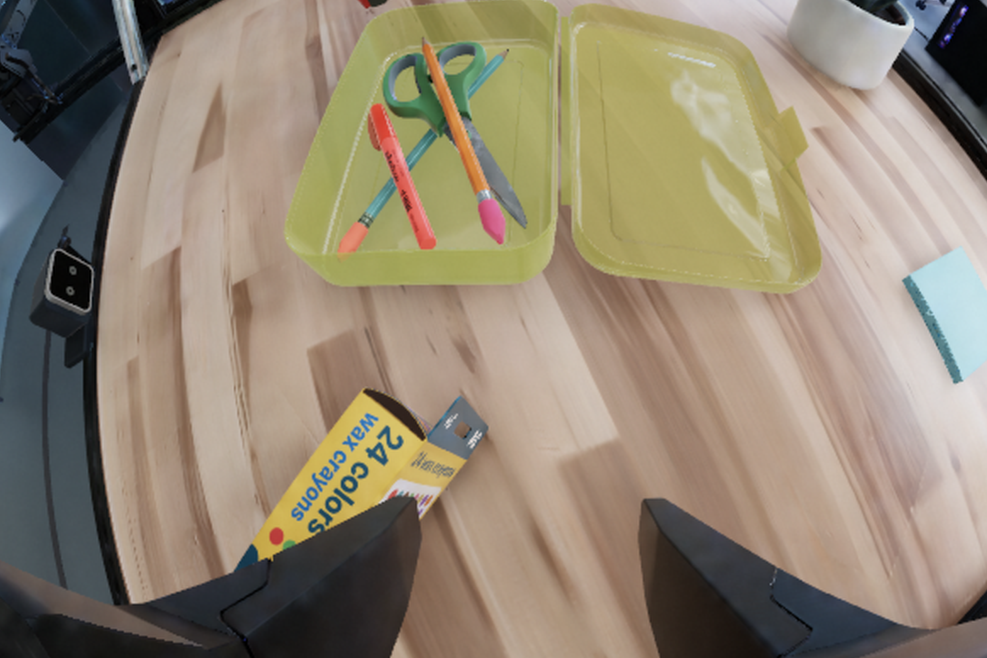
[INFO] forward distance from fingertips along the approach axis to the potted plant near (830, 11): 217 mm
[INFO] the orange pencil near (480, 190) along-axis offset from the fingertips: 150 mm
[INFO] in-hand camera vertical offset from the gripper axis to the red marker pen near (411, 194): 85 mm up
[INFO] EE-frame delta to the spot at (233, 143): 242 mm left / 150 mm up / 224 mm forward
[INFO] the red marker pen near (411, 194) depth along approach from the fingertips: 159 mm
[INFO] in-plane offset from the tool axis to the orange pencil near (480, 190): 31 mm left / 83 mm up
